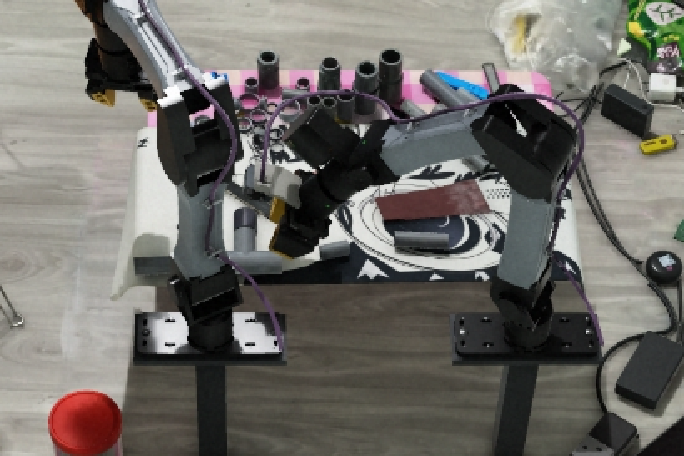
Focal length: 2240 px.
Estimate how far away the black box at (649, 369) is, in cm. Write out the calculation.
Real size ~ 7.4 cm
Edges: (630, 358), (671, 382)
Size in pixels = sqrt((671 - 630)**2 + (382 - 358)**2) = 48 px
Depth = focal length * real size / size in pixels = 2240 * 7.4 / 48 = 345.3 cm
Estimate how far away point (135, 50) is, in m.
2.81
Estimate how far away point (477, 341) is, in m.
3.11
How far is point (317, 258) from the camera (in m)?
3.20
